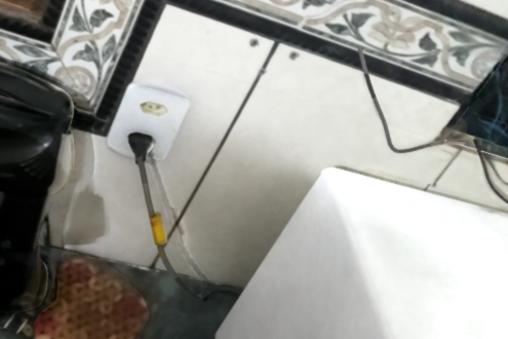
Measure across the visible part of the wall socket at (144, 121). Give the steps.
Physical size ≈ 8.7 cm
Edges: (118, 110), (175, 134)
Size in pixels = sqrt((175 - 118)^2 + (134 - 110)^2) = 62 px
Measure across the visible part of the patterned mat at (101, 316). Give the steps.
Physical size ≈ 16.4 cm
Edges: (38, 316), (148, 316)
Size in pixels = 148 - 38 = 110 px
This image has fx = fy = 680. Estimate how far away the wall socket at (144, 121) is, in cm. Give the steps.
Distance = focal length * physical size / size in pixels = 680 * 8.7 / 62 = 95.4 cm
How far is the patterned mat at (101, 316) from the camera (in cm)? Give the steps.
Distance = focal length * physical size / size in pixels = 680 * 16.4 / 110 = 101.4 cm
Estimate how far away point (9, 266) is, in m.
0.883
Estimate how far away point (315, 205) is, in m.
0.829
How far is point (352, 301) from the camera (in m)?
0.703
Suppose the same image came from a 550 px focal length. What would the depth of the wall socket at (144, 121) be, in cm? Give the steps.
Distance = focal length * physical size / size in pixels = 550 * 8.7 / 62 = 77.2 cm
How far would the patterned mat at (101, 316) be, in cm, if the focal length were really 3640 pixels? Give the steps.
Distance = focal length * physical size / size in pixels = 3640 * 16.4 / 110 = 542.7 cm
